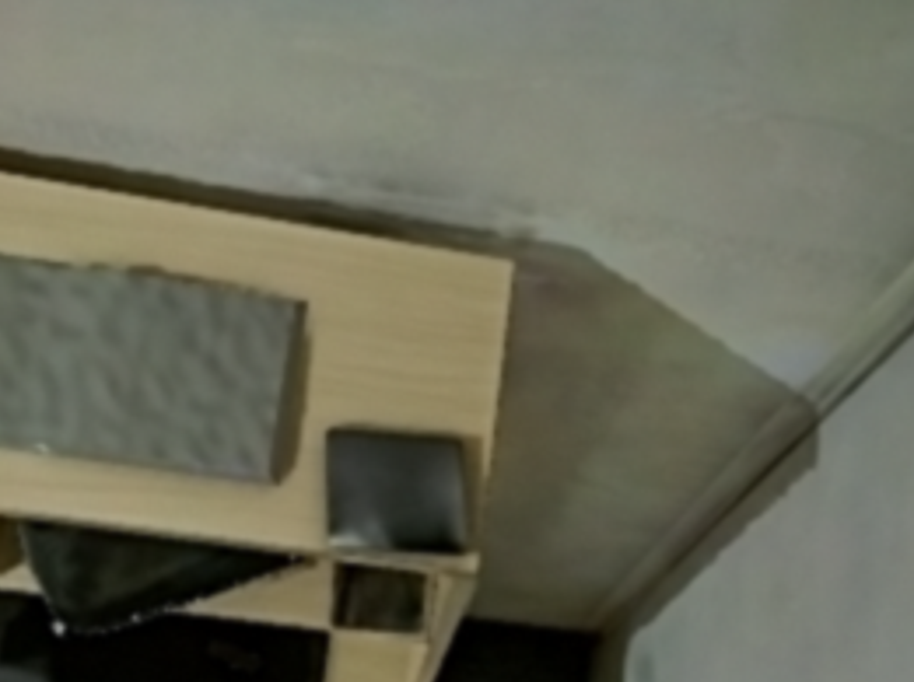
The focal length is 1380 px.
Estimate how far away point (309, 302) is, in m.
1.035
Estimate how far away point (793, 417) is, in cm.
145.4
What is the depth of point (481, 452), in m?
1.031
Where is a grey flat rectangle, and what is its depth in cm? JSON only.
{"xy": [99, 330], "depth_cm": 98.6}
